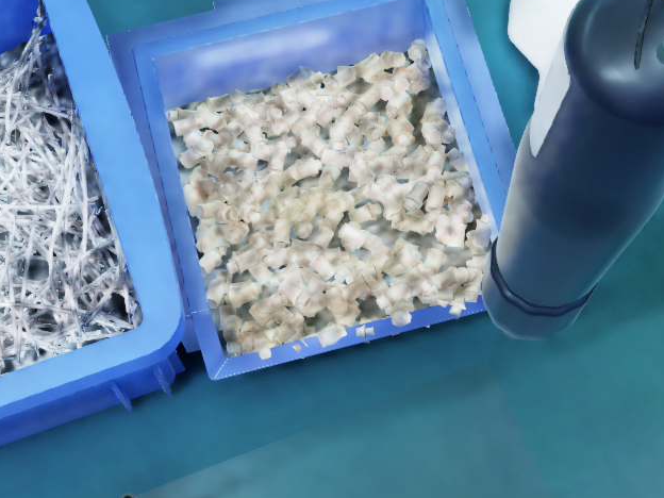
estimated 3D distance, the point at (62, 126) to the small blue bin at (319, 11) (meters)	0.112
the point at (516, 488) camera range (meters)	0.534
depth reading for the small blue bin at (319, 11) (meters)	0.552
